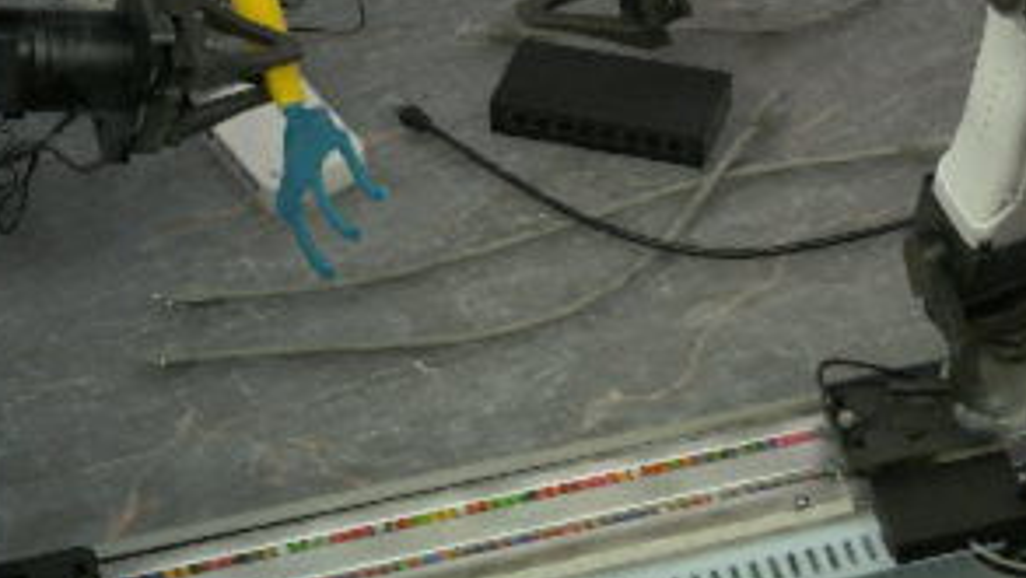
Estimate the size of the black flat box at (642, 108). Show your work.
Real size ≈ 14.6 cm
Opposite edges: (497, 84), (724, 122)
Size in pixels = sqrt((724 - 497)^2 + (122 - 84)^2) = 230 px
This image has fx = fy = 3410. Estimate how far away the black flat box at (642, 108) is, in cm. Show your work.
Distance from the camera = focal length * real size / size in pixels = 3410 * 14.6 / 230 = 216.5 cm
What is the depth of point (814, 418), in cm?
198.7
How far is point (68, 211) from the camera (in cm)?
209.5
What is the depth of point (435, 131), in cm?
214.1
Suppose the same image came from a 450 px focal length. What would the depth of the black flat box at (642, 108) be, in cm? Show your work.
Distance from the camera = focal length * real size / size in pixels = 450 * 14.6 / 230 = 28.6 cm
